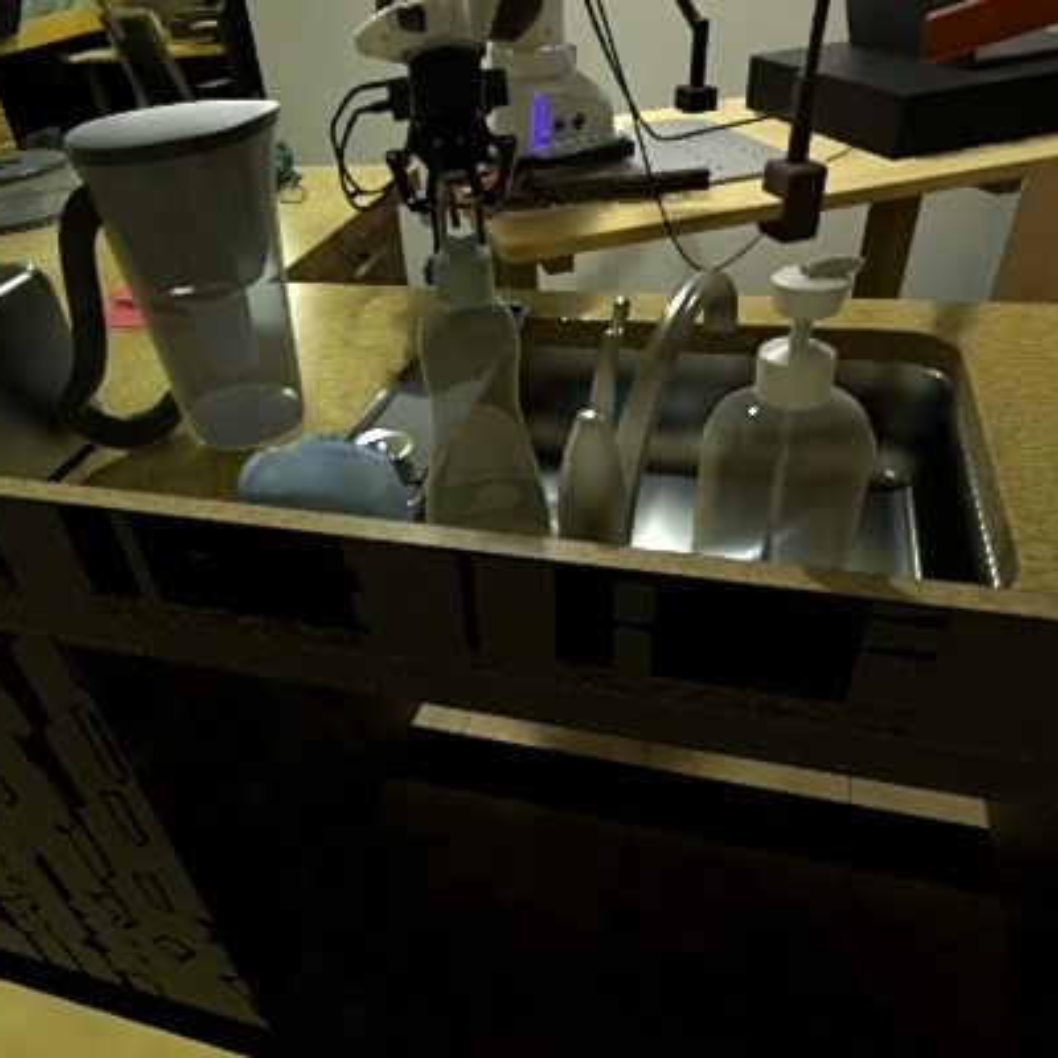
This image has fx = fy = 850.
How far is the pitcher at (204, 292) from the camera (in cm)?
68.8
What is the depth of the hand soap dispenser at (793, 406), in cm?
44.0
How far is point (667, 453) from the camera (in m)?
1.014
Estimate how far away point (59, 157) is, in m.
1.493
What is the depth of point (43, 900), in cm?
105.3
